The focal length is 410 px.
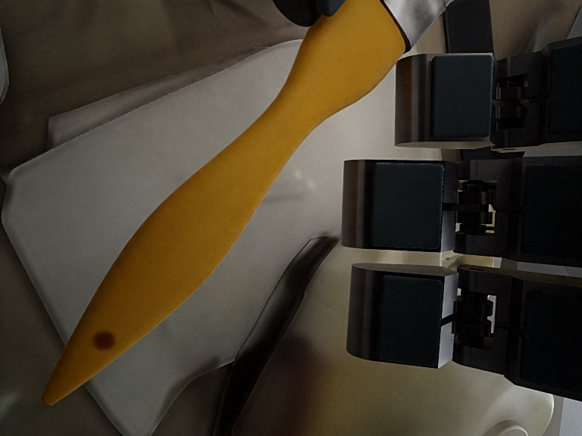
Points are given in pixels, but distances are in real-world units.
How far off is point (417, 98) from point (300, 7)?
1.61 inches

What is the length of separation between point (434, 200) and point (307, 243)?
0.14 metres

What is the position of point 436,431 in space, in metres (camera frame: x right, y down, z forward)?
(0.058, 0.086, 0.163)

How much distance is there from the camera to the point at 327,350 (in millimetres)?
216

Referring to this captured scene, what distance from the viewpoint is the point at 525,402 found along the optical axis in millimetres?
188

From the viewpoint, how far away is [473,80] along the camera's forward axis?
11.0 cm

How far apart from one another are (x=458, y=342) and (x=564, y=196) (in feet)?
0.16

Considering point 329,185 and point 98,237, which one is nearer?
point 98,237

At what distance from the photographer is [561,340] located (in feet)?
0.31

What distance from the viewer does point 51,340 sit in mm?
185

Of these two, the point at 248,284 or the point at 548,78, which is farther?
the point at 248,284

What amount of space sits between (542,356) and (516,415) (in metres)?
0.11

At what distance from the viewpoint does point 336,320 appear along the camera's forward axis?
0.22 metres

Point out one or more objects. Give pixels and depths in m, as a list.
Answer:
- flat scrap (98, 111): 0.173 m
- yellow brush (168, 247): 0.092 m

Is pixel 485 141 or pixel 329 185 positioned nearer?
pixel 485 141

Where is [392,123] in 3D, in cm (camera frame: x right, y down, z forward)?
(6.5, -6.0, 25.8)

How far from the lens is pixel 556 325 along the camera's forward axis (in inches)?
3.72

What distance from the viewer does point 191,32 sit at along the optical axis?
188mm
